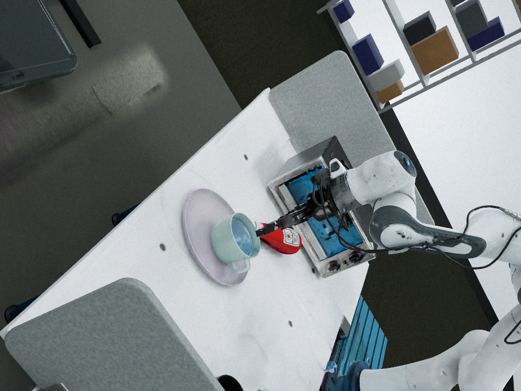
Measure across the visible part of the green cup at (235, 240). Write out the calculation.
Actual span ≈ 13.8 cm
Opposite edges: (223, 220), (250, 266)
Span in pixels = √((250 - 223)² + (266 - 220)²) = 53 px
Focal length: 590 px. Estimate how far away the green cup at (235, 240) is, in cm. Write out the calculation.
Depth = focal length × actual span / span in pixels = 590 × 13.8 / 53 = 153.6 cm
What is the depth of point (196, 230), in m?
1.506
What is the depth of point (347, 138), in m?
2.139
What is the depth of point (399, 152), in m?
1.317
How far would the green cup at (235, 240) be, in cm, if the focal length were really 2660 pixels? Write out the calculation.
Depth = focal length × actual span / span in pixels = 2660 × 13.8 / 53 = 692.6 cm
